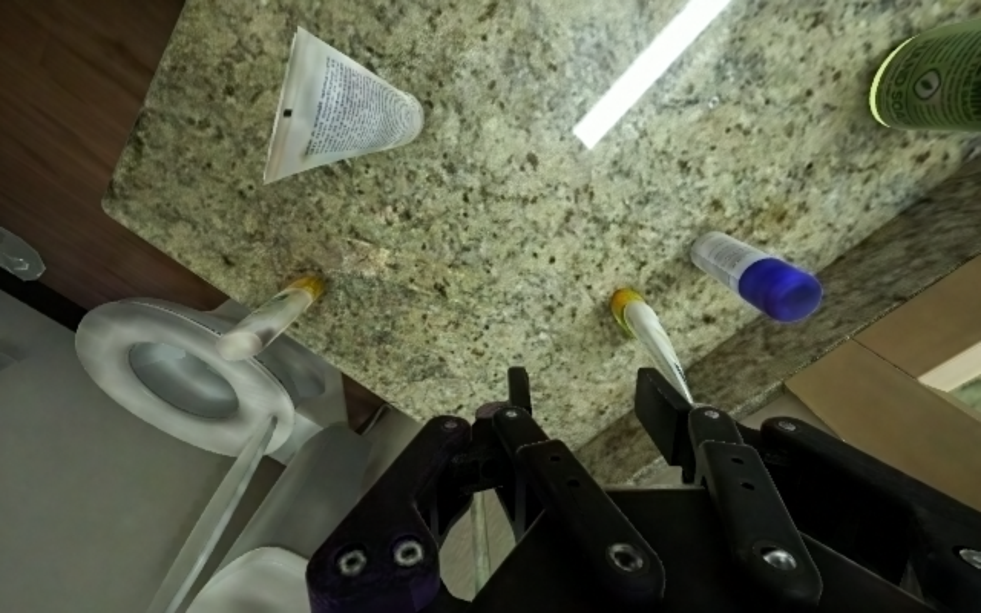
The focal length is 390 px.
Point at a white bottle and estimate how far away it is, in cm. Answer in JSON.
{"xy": [242, 334], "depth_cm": 28.6}
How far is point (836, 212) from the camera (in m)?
0.346
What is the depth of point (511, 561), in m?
0.074
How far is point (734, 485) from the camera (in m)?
0.083
